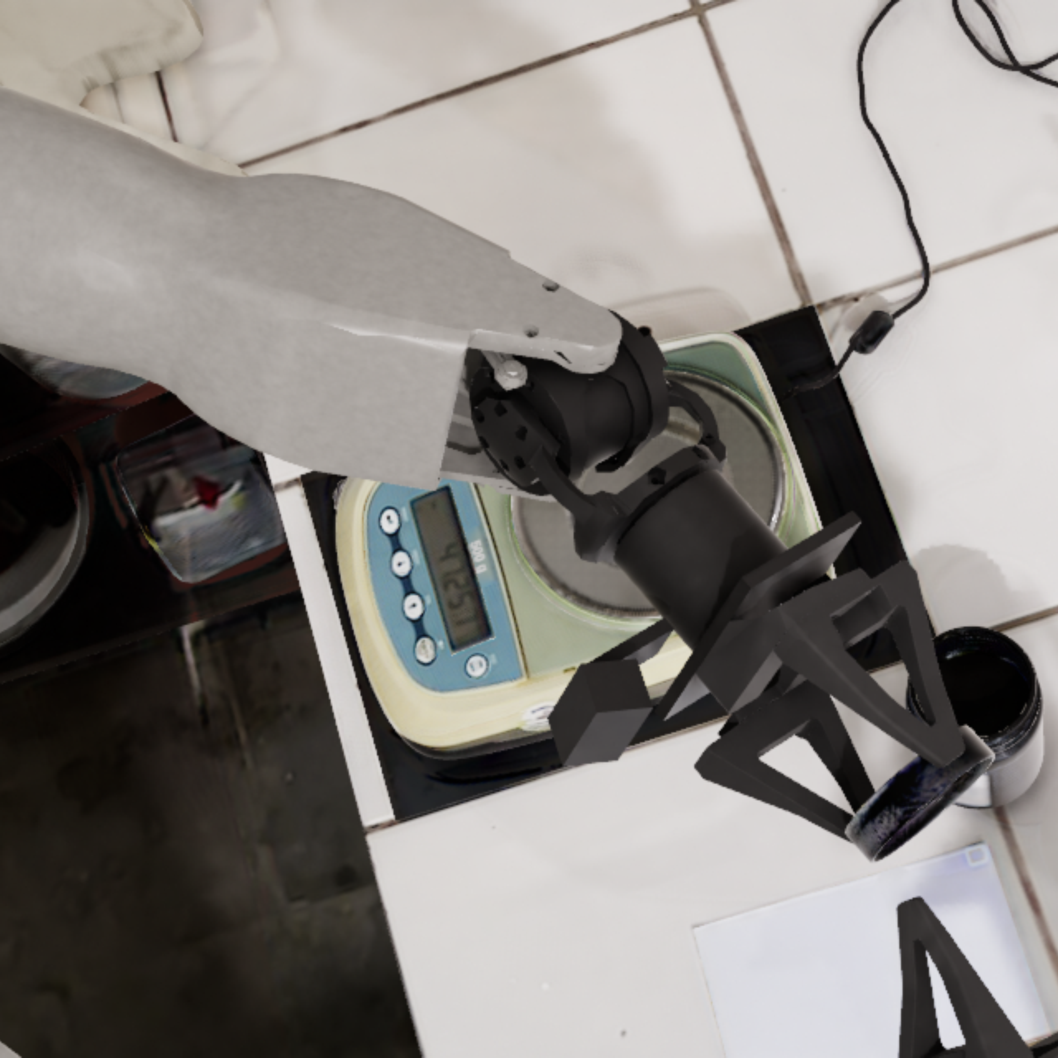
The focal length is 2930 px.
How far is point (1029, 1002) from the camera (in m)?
1.378
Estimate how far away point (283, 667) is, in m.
2.494
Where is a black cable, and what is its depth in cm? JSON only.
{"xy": [880, 323], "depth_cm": 150.7}
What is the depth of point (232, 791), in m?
2.458
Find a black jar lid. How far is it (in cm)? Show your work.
Location: (906, 817)
Edges: (856, 847), (981, 739)
Apparent size = √((981 - 856)² + (847 - 739)²) = 165 px
Physical size ≈ 6.5 cm
Distance = focal length × physical size / apparent size = 2930 × 6.5 / 165 = 115.4 cm
